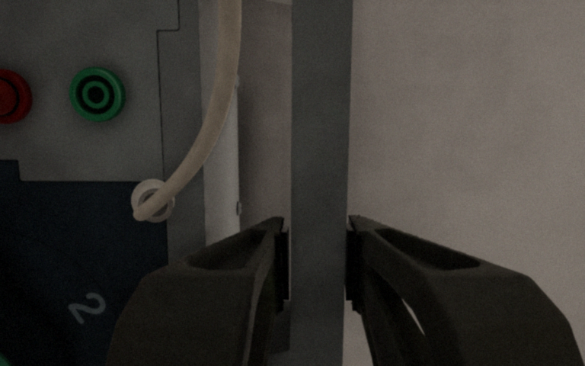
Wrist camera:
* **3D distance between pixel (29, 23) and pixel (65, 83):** 1.6 cm
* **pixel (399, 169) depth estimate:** 20.9 cm
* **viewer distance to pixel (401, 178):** 21.0 cm
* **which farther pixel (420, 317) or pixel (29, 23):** pixel (29, 23)
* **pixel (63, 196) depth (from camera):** 13.0 cm
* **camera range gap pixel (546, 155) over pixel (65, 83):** 8.3 cm
